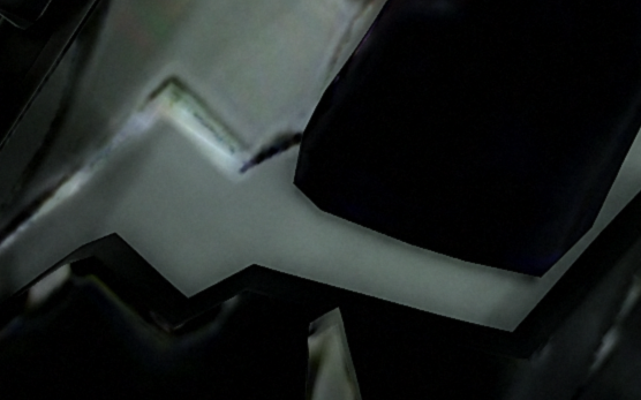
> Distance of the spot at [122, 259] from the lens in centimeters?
13cm
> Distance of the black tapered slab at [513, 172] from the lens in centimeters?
12cm
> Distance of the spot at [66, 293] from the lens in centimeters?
12cm
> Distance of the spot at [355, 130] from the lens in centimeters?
12cm
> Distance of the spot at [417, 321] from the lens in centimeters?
13cm
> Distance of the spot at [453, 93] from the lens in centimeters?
12cm
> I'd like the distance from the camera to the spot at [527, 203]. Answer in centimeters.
12cm
